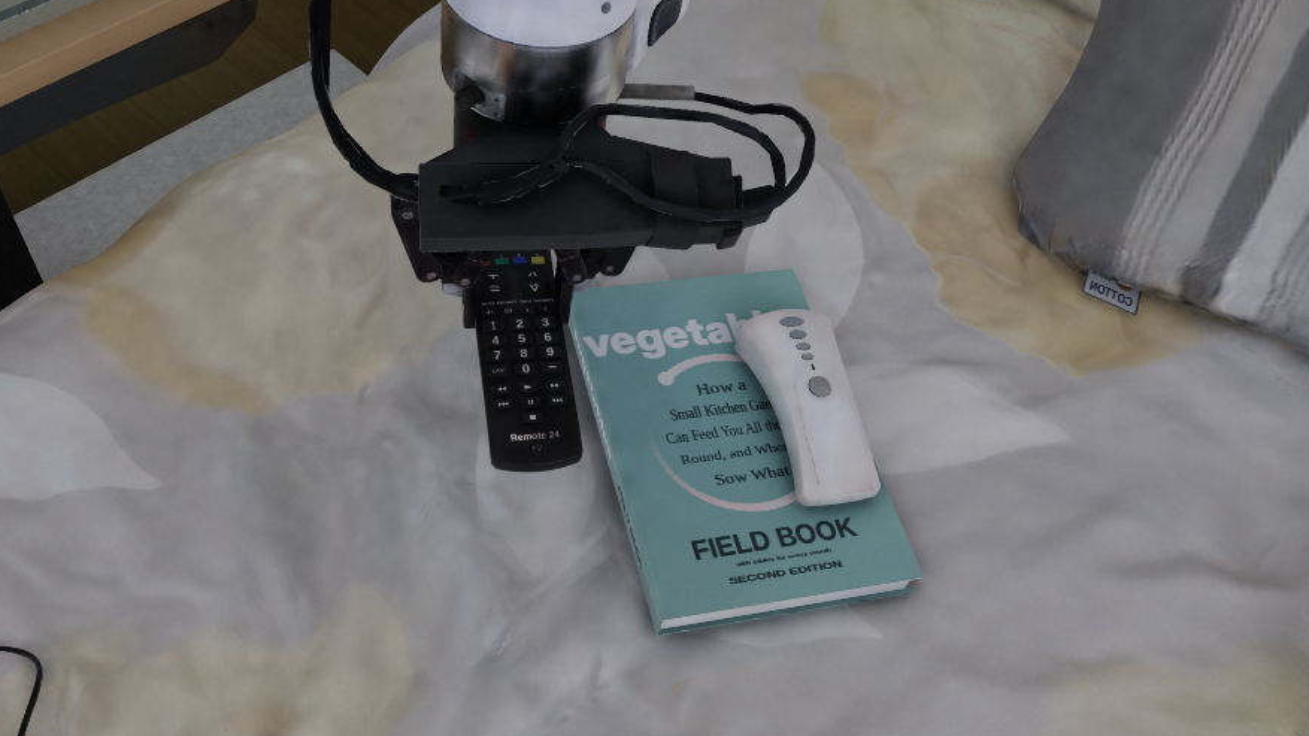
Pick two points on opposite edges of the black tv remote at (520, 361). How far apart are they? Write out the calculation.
True span ≈ 4.9 cm
Edges: (479, 366), (566, 356)
Span in the image = √((566 - 479)² + (366 - 356)²) = 88 px
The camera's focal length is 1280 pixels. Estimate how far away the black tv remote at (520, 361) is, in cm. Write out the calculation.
Depth = focal length · true span / span in the image = 1280 · 4.9 / 88 = 71.3 cm
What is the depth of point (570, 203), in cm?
55.7
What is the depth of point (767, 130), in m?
0.993
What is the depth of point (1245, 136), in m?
0.854
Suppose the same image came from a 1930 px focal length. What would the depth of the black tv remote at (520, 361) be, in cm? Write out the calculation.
Depth = focal length · true span / span in the image = 1930 · 4.9 / 88 = 107.5 cm
